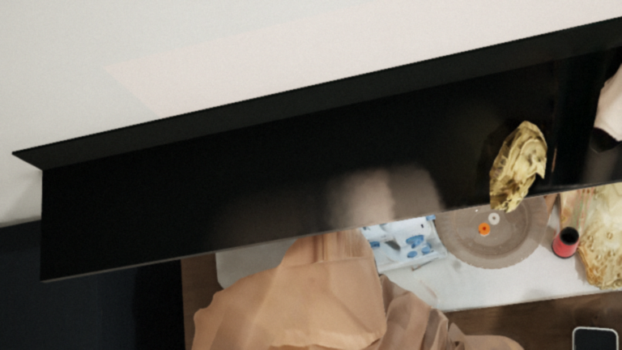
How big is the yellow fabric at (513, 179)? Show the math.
Real span ≈ 14.8 cm
Opposite edges: (498, 210), (539, 128)
Span in pixels = √((539 − 498)² + (210 − 128)²) = 92 px
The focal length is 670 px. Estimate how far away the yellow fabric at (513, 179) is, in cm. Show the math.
Distance from the camera = focal length × real span ÷ span in pixels = 670 × 14.8 ÷ 92 = 107.8 cm
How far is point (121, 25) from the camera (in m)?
0.918
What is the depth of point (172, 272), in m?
1.915
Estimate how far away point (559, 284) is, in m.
1.288
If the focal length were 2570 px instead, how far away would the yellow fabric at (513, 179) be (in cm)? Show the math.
Distance from the camera = focal length × real span ÷ span in pixels = 2570 × 14.8 ÷ 92 = 413.4 cm
